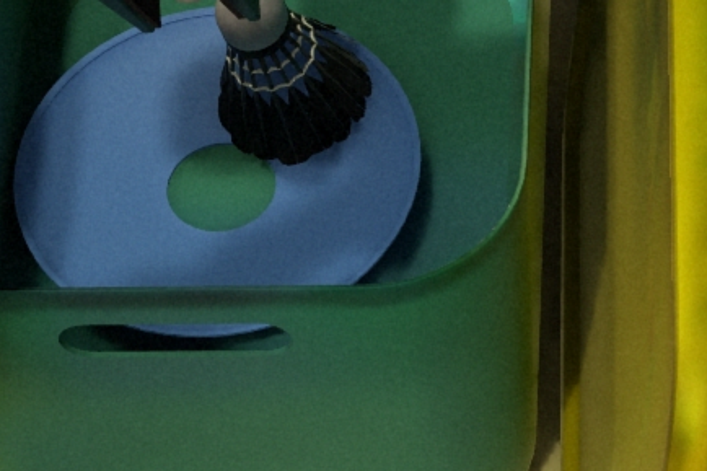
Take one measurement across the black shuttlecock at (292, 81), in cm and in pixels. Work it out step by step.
Physical size: about 6.0 cm
Endpoints: (220, 84), (369, 79)
Apparent size = sqrt((369 - 220)^2 + (84 - 79)^2) = 149 px
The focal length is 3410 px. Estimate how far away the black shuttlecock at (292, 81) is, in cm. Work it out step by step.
Distance from the camera = focal length * physical size / apparent size = 3410 * 6.0 / 149 = 137.3 cm
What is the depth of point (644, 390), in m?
1.096
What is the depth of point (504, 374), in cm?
115.1
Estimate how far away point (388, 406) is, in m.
1.132
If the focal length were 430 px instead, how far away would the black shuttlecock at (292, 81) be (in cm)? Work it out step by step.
Distance from the camera = focal length * physical size / apparent size = 430 * 6.0 / 149 = 17.3 cm
